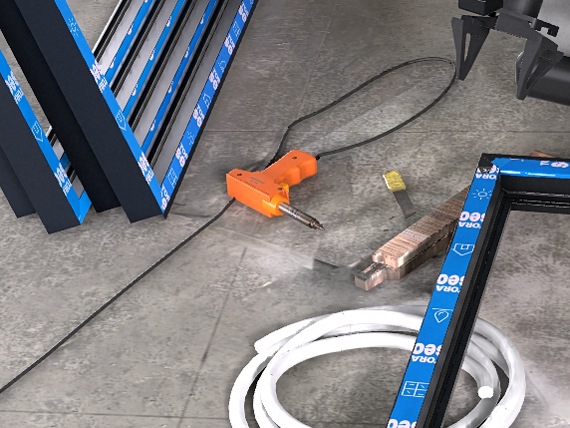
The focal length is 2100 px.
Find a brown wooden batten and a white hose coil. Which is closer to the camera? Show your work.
Brown wooden batten: pixel (407, 253), depth: about 255.9 cm
White hose coil: pixel (267, 412), depth: about 230.5 cm
Comparison: 230.5 < 255.9
Answer: white hose coil
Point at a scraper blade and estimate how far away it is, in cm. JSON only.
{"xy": [402, 198], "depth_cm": 273.0}
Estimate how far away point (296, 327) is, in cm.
245.5
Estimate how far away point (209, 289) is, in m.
2.581
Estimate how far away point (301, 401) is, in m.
2.360
